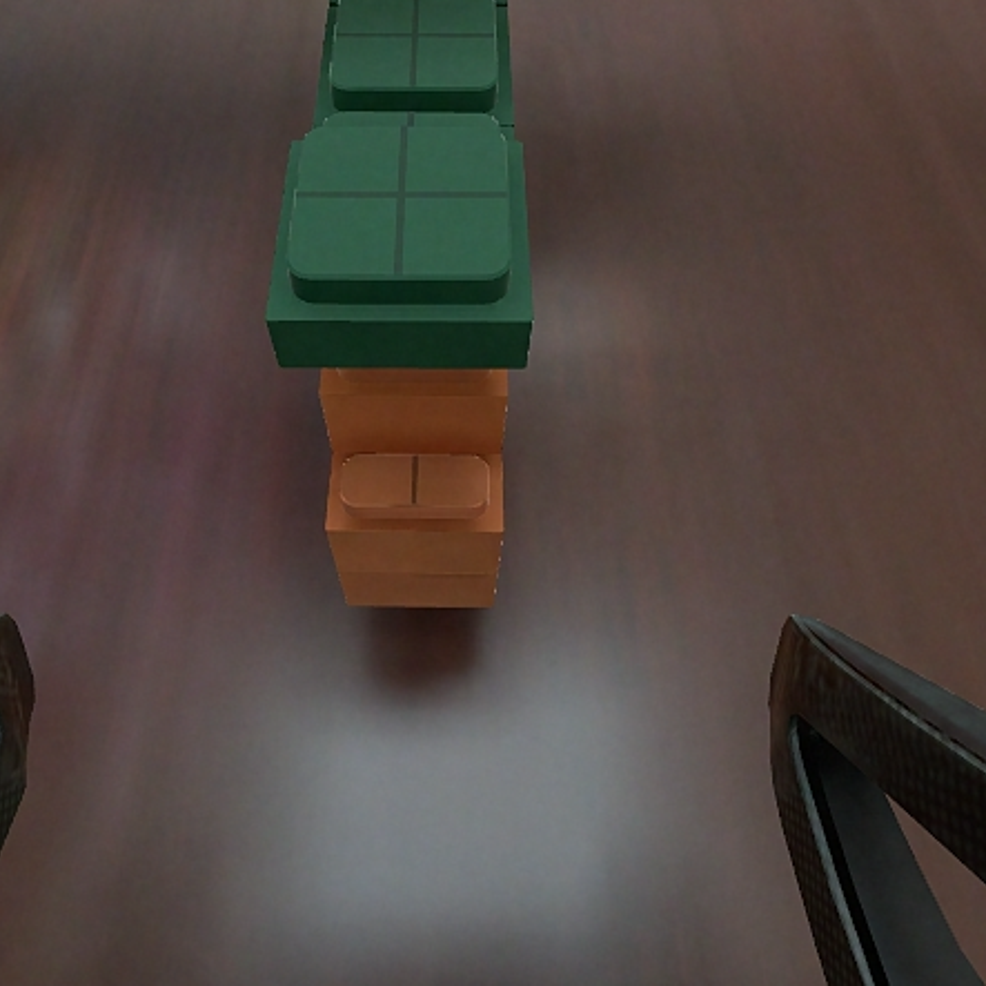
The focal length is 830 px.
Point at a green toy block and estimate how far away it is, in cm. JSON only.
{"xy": [450, 241], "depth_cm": 9.7}
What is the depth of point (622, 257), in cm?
26.8
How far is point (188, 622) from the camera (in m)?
0.205
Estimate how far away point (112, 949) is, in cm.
17.0
